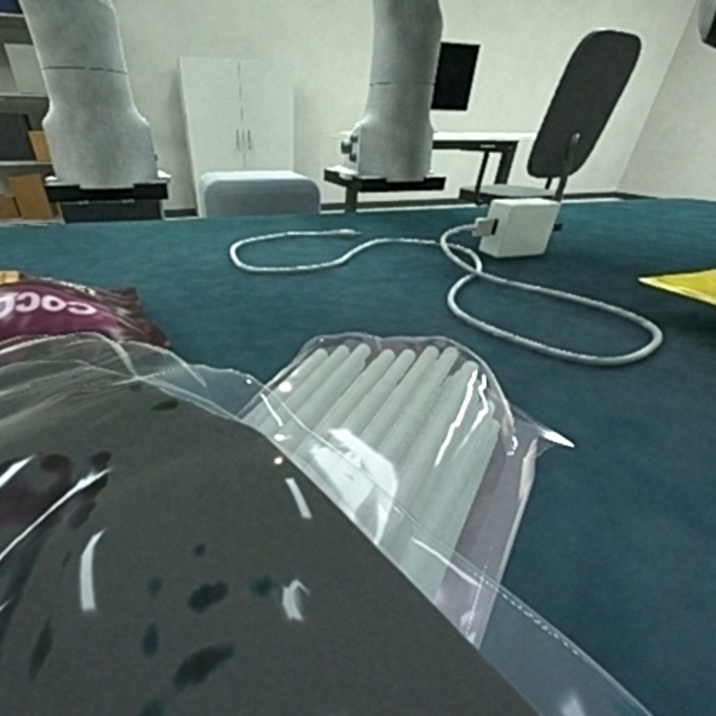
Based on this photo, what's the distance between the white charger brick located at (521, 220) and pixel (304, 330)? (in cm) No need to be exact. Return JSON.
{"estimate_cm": 24}

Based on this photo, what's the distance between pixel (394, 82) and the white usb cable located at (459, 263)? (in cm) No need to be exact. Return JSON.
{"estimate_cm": 52}

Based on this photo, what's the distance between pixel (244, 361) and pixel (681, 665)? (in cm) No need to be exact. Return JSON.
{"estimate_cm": 17}

